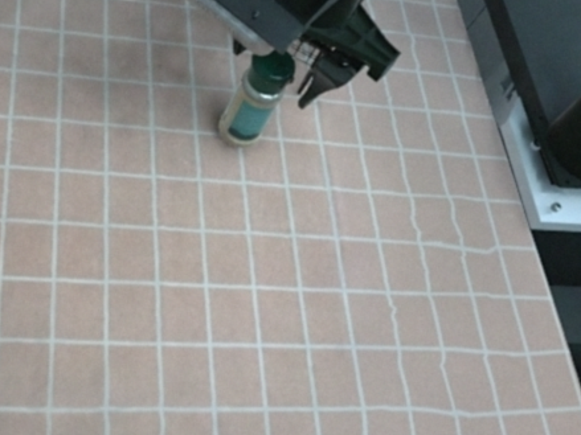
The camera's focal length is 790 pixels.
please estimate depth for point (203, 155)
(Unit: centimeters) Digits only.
67.4
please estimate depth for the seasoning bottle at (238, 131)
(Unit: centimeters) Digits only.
66.8
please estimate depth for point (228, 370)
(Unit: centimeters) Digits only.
59.6
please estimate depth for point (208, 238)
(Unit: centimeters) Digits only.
63.9
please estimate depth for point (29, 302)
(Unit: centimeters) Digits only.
56.6
